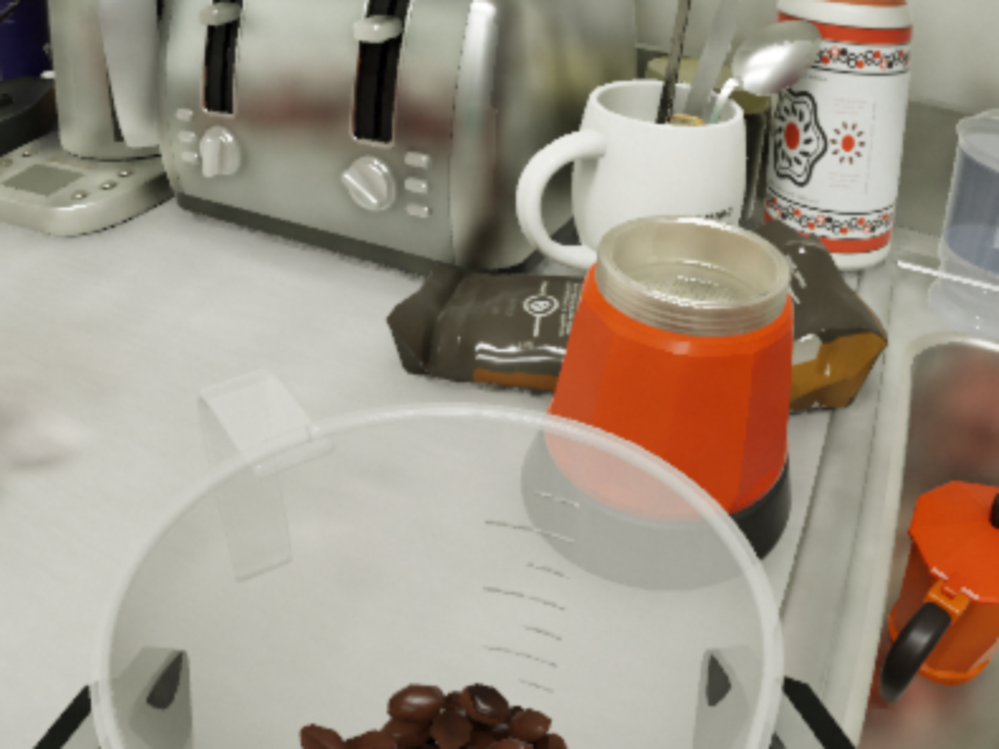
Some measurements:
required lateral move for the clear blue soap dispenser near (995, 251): right
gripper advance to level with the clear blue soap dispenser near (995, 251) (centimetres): 31.5
